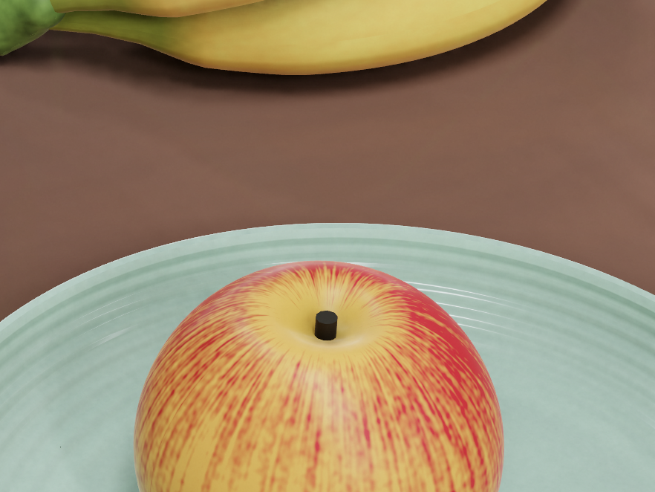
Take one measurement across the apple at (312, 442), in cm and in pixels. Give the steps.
Physical span ≈ 7.2 cm
Endpoints: (133, 442), (504, 442)
Apparent span = 504 − 133 = 371 px
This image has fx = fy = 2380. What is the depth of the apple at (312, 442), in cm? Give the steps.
Distance = focal length × physical span / apparent span = 2380 × 7.2 / 371 = 46.2 cm
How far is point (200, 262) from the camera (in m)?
0.554
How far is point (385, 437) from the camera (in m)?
0.445
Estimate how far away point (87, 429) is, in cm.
52.4
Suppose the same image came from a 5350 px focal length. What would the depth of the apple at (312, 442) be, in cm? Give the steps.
Distance = focal length × physical span / apparent span = 5350 × 7.2 / 371 = 103.8 cm
